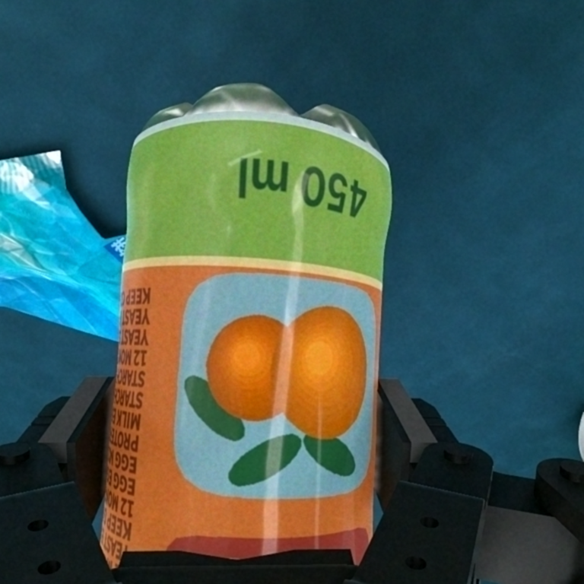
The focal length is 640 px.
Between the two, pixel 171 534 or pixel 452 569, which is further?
pixel 171 534

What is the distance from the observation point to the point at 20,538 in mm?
77

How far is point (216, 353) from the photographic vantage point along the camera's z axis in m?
0.121

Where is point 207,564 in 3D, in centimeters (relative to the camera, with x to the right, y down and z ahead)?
(-1.1, 3.6, 8.4)

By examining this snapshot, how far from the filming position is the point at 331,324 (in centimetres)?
12.7

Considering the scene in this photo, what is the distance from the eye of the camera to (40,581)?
69mm

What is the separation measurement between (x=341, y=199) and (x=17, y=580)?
3.46 inches

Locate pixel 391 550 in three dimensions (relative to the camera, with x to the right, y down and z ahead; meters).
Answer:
(0.012, 0.031, 0.076)

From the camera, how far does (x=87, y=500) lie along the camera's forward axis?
0.406ft

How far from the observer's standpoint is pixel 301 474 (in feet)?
0.396

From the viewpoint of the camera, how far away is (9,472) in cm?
10.1

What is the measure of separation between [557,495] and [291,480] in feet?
0.152

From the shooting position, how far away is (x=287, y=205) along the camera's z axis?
125 mm

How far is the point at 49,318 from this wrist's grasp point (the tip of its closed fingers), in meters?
0.182

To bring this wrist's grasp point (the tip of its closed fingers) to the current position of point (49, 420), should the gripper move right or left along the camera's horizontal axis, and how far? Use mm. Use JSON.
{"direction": "left", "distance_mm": 39}

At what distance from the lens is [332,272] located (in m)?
0.128

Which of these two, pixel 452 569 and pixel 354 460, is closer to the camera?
pixel 452 569

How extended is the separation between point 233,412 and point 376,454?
4.0cm

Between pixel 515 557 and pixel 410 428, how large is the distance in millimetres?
29

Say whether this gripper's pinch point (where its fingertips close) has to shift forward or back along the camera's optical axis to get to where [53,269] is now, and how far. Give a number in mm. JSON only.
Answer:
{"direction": "forward", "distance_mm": 107}

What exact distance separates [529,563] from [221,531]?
0.175ft

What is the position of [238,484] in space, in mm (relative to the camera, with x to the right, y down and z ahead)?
(-10, 36, 118)

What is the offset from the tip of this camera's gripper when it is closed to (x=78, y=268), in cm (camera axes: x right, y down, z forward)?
(-7.6, -4.0, 10.8)

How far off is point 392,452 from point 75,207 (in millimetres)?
180
